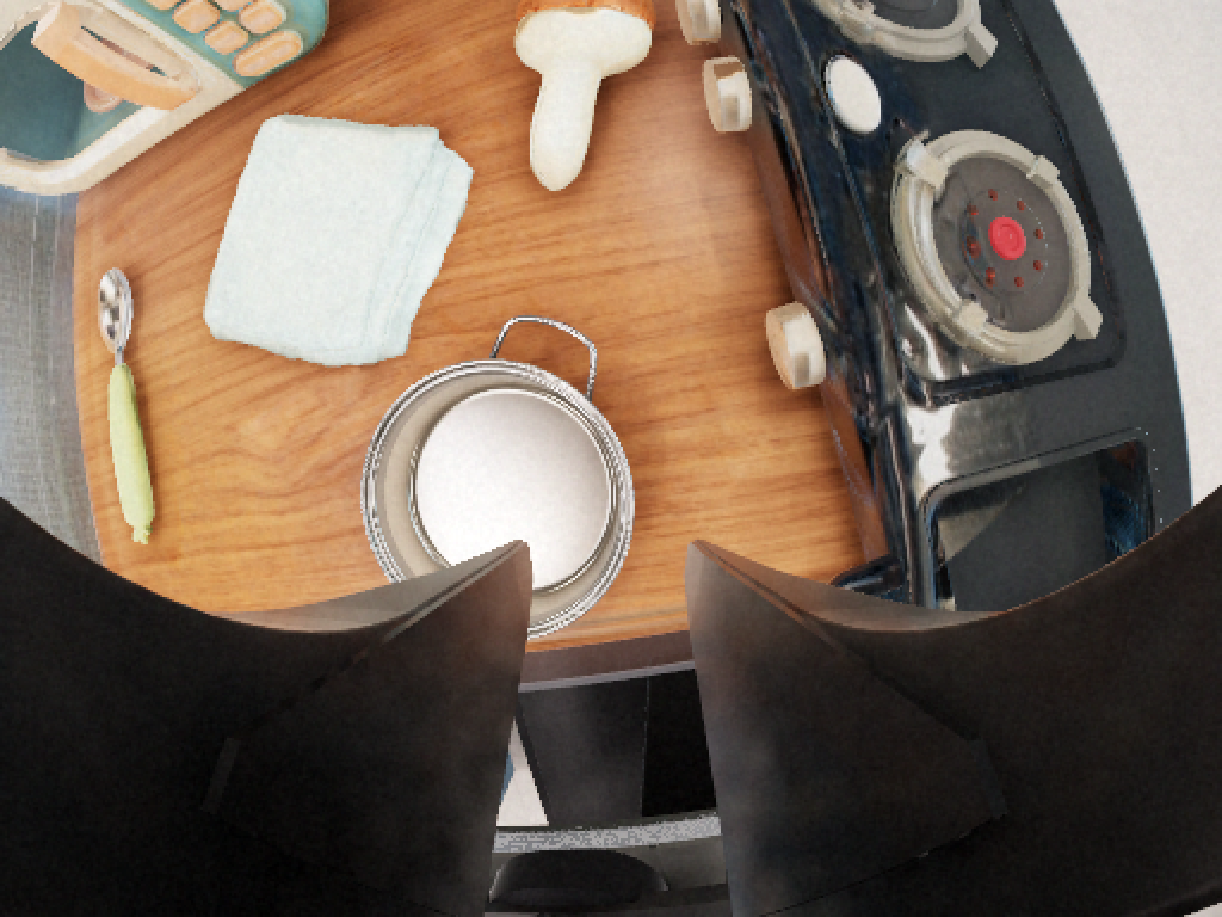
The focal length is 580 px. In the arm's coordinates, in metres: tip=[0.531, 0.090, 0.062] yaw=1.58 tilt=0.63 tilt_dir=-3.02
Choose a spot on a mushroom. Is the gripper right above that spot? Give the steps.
Mushroom: pixel (588, 48)
Going straight down, the gripper lands at: (628, 497)
Gap right in the picture ≈ -0.013 m
Gap up in the picture ≈ 0.160 m
Picture right, in the arm's axes = (cos(yaw), sin(yaw)) = (cos(1.58), sin(1.58)) = (-0.009, 1.000)
Picture up, in the arm's axes = (-sin(yaw), cos(yaw)) = (-1.000, -0.009)
Move = gap right * picture right + gap up * picture up = -0.013 * (-0.009, 1.000) + 0.160 * (-1.000, -0.009) = (-0.160, -0.014) m
Goal = tip + move = (0.531, 0.090) + (-0.160, -0.014) = (0.371, 0.076) m
Distance to move = sqrt((-0.160)^2 + (-0.014)^2) = 0.161 m
Lined up (within 0.02 m)? 0.161 >= 0.02, so no
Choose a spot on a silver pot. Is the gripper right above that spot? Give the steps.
Silver pot: pixel (514, 457)
Going straight down, the gripper lands at: (628, 497)
Gap right in the picture ≈ -0.045 m
Gap up in the picture ≈ 0.010 m
Picture right, in the arm's axes = (cos(yaw), sin(yaw)) = (cos(1.58), sin(1.58)) = (-0.009, 1.000)
Picture up, in the arm's axes = (-sin(yaw), cos(yaw)) = (-1.000, -0.009)
Move = gap right * picture right + gap up * picture up = -0.045 * (-0.009, 1.000) + 0.010 * (-1.000, -0.009) = (-0.010, -0.045) m
Goal = tip + move = (0.531, 0.090) + (-0.010, -0.045) = (0.521, 0.045) m
Distance to move = sqrt((-0.010)^2 + (-0.045)^2) = 0.046 m
Lined up (within 0.02 m)? 0.046 >= 0.02, so no
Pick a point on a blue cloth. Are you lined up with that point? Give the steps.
Blue cloth: pixel (332, 208)
Going straight down, the gripper lands at: (628, 497)
Gap right in the picture ≈ -0.127 m
Gap up in the picture ≈ 0.118 m
Picture right, in the arm's axes = (cos(yaw), sin(yaw)) = (cos(1.58), sin(1.58)) = (-0.009, 1.000)
Picture up, in the arm's axes = (-sin(yaw), cos(yaw)) = (-1.000, -0.009)
Move = gap right * picture right + gap up * picture up = -0.127 * (-0.009, 1.000) + 0.118 * (-1.000, -0.009) = (-0.117, -0.128) m
Goal = tip + move = (0.531, 0.090) + (-0.117, -0.128) = (0.414, -0.038) m
Distance to move = sqrt((-0.117)^2 + (-0.128)^2) = 0.173 m
Lined up (within 0.02 m)? 0.173 >= 0.02, so no
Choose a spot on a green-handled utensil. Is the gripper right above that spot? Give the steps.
Green-handled utensil: pixel (130, 493)
Going straight down, the gripper lands at: (628, 497)
Gap right in the picture ≈ -0.258 m
Gap up in the picture ≈ -0.008 m
Picture right, in the arm's axes = (cos(yaw), sin(yaw)) = (cos(1.58), sin(1.58)) = (-0.009, 1.000)
Picture up, in the arm's axes = (-sin(yaw), cos(yaw)) = (-1.000, -0.009)
Move = gap right * picture right + gap up * picture up = -0.258 * (-0.009, 1.000) + (-0.008) * (-1.000, -0.009) = (0.010, -0.258) m
Goal = tip + move = (0.531, 0.090) + (0.010, -0.258) = (0.541, -0.168) m
Distance to move = sqrt(0.010^2 + (-0.258)^2) = 0.258 m
Lined up (within 0.02 m)? 0.258 >= 0.02, so no
